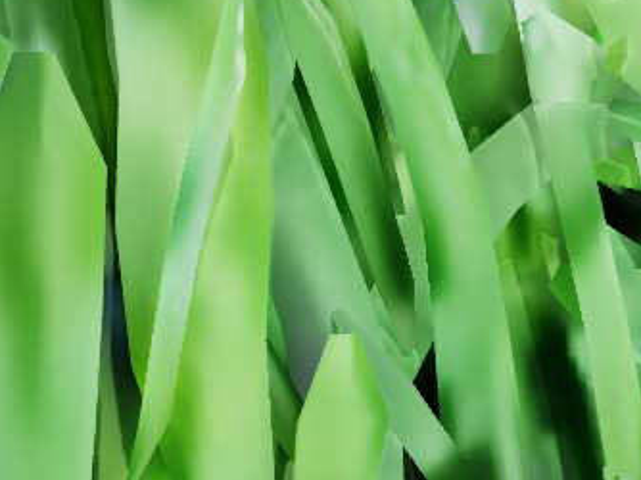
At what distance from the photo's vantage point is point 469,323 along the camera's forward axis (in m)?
0.173

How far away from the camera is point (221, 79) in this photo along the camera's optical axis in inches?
5.48

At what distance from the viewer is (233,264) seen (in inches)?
6.04

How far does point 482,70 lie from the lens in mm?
194

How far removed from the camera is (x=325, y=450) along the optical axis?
0.497 feet

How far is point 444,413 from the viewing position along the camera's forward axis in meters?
0.177

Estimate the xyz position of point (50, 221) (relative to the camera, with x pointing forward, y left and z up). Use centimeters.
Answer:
(13.5, 2.1, 0.1)

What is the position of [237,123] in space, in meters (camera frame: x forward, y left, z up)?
(0.150, 0.007, 0.010)

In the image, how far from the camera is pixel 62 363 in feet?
0.455

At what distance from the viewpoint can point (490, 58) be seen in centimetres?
19.4

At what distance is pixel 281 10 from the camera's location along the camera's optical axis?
0.164 m
